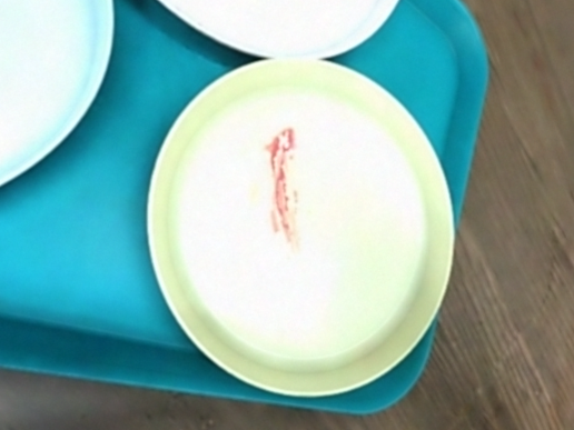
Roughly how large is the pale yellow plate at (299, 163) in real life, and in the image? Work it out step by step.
True size ~ 18.3 cm
Opposite edges: (300, 58), (300, 395)
Size in pixels = 395 - 58 = 337 px
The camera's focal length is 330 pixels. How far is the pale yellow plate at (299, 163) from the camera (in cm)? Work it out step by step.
Distance from the camera = focal length * true size / size in pixels = 330 * 18.3 / 337 = 17.9 cm
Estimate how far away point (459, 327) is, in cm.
26.2
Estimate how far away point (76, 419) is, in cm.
14.9
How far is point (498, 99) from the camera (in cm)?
29.6
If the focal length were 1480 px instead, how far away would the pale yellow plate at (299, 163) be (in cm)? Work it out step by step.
Distance from the camera = focal length * true size / size in pixels = 1480 * 18.3 / 337 = 80.4 cm
